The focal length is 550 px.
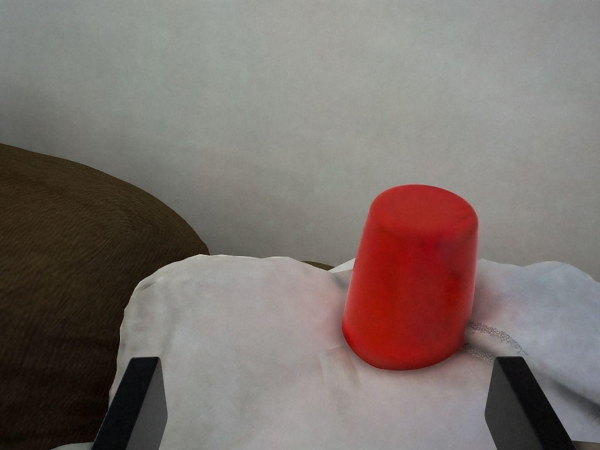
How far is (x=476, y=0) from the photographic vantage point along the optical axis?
0.470 m

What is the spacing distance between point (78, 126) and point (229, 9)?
0.901 ft

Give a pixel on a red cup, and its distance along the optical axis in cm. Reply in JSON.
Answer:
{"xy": [416, 303], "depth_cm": 27.5}

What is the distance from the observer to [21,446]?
351mm

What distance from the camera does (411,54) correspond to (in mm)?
503

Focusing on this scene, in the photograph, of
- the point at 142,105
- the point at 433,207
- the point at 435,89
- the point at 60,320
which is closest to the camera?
the point at 433,207

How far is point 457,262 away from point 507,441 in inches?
5.62

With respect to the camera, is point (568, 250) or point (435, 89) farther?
point (435, 89)

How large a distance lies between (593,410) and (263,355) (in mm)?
166

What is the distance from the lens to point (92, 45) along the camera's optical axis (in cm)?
69.1

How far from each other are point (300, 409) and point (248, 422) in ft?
0.088

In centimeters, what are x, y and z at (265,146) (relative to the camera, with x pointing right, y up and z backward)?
(-3.7, 8.5, -59.1)

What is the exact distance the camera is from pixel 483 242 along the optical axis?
49.6 cm

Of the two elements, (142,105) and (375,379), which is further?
(142,105)

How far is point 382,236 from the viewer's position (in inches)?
10.66

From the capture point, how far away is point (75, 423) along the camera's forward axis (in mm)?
374

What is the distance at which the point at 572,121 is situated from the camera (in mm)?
448

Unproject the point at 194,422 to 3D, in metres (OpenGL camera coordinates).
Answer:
(-0.052, -0.097, -0.271)
